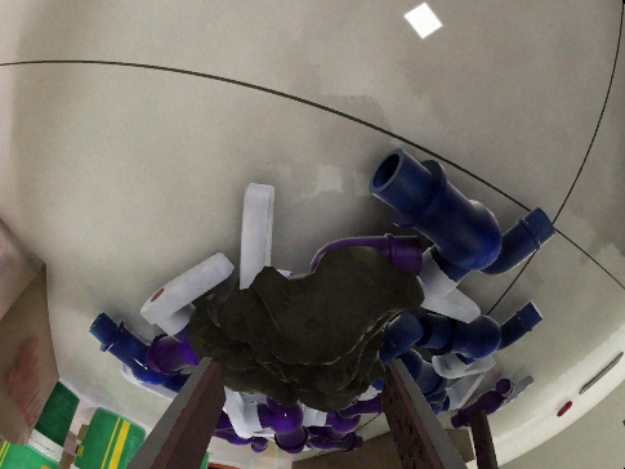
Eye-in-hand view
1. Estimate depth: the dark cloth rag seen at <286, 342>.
0.086 m
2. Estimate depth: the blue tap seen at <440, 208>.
0.083 m
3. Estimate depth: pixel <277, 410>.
0.151 m
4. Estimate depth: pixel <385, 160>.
0.092 m
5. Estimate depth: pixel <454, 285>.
0.103 m
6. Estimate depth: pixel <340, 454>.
0.282 m
